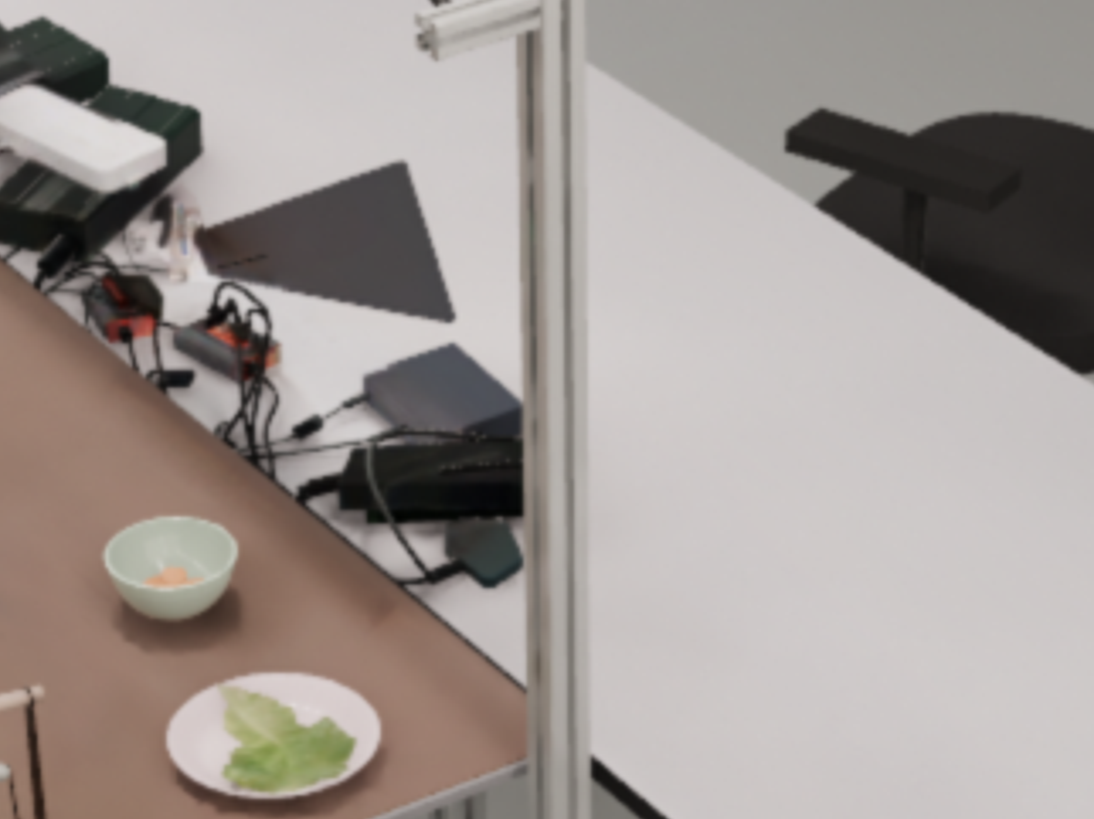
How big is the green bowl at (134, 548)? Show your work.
Real size ~ 11.7 cm
Opposite edges: (105, 567), (233, 567)
Apparent size = 233 - 105 = 128 px
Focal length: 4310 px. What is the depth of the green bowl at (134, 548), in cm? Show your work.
Depth = focal length * real size / apparent size = 4310 * 11.7 / 128 = 394.0 cm
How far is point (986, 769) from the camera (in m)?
3.704
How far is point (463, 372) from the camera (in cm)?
424.6
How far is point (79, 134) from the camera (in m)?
4.606
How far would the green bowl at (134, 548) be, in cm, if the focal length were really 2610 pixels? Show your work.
Depth = focal length * real size / apparent size = 2610 * 11.7 / 128 = 238.6 cm
